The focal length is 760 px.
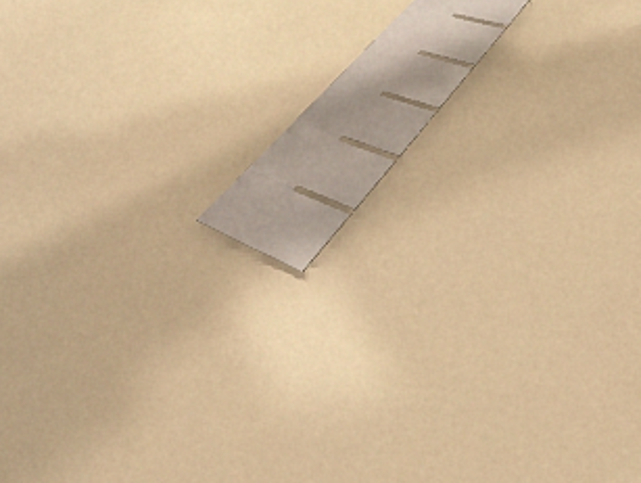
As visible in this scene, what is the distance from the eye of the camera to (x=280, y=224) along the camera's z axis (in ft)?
0.55

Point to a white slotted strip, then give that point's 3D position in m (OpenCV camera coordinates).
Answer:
[429, 21], at (0.031, -0.062, 0.216)

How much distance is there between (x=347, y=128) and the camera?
7.42 inches

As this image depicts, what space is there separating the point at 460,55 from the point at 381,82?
0.02 meters

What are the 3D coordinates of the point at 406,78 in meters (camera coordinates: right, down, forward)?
(0.022, -0.043, 0.200)

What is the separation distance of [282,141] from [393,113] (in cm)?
2.8

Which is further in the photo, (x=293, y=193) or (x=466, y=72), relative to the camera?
(x=466, y=72)

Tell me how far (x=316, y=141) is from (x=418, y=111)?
0.03 metres

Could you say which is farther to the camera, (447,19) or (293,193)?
(447,19)

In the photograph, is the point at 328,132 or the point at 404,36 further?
the point at 404,36

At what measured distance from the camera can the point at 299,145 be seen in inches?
7.31

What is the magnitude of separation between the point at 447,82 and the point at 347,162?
3.8 cm

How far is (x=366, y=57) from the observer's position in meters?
0.21

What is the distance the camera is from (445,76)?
19.9 cm

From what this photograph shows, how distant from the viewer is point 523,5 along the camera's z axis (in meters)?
0.22

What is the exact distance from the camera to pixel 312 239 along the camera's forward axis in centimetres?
16.5

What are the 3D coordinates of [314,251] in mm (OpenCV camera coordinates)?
(-1, 2, 163)

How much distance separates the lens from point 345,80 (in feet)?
0.66
